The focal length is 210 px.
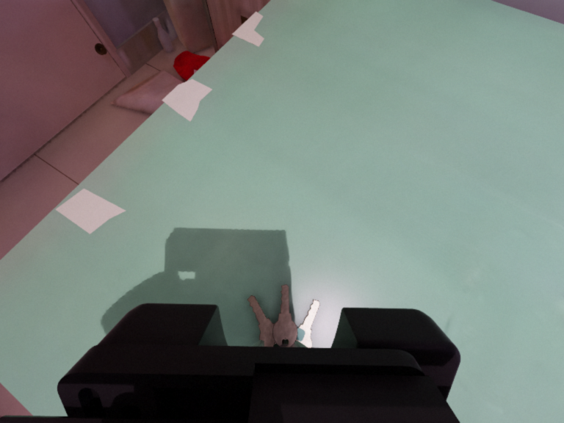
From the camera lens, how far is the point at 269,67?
0.254 metres

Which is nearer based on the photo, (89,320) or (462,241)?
(89,320)

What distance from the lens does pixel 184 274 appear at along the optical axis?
173mm

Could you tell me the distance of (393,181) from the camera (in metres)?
0.205

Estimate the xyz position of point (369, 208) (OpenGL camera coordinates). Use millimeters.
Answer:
(82, 3, -195)

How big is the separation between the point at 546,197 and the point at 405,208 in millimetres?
140

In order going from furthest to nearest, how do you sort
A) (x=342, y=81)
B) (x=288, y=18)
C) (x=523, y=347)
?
(x=288, y=18)
(x=342, y=81)
(x=523, y=347)

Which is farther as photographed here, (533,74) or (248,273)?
(533,74)

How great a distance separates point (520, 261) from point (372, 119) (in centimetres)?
18.5

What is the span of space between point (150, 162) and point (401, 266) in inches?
9.94

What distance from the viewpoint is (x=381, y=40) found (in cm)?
27.3

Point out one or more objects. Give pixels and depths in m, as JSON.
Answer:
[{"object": "keys", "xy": [276, 329], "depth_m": 0.157}, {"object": "bottle", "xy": [169, 45], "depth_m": 0.996}]

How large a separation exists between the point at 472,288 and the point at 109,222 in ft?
1.035

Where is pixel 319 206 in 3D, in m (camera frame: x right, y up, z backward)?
(0.034, 0.004, -0.195)

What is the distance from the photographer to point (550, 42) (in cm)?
27.6

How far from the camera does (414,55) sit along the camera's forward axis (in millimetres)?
264

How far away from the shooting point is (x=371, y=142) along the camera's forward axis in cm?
22.0

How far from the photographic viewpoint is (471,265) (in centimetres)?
17.9
